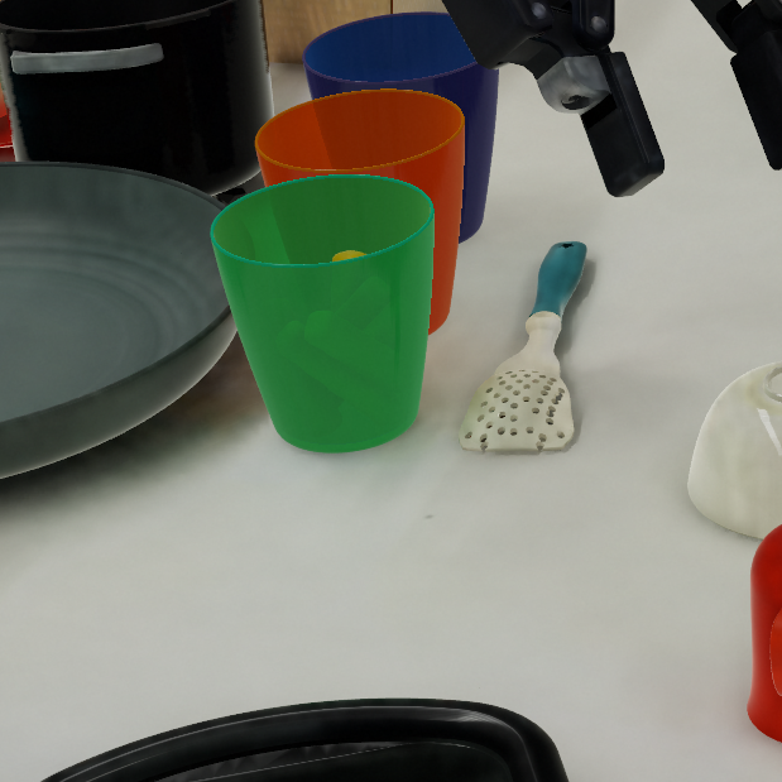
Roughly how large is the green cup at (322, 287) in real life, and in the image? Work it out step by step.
Real span ≈ 10.0 cm
Edge pixels: (322, 175), (322, 452)
Span in pixels = 452 - 175 = 277 px
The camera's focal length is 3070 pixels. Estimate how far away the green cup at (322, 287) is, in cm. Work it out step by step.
Distance from the camera = focal length × real span / span in pixels = 3070 × 10.0 / 277 = 110.8 cm
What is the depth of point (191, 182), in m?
1.241
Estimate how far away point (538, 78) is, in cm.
86.5
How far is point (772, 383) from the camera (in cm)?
100.2
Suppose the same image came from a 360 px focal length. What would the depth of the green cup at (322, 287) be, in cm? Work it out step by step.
Distance from the camera = focal length × real span / span in pixels = 360 × 10.0 / 277 = 13.0 cm
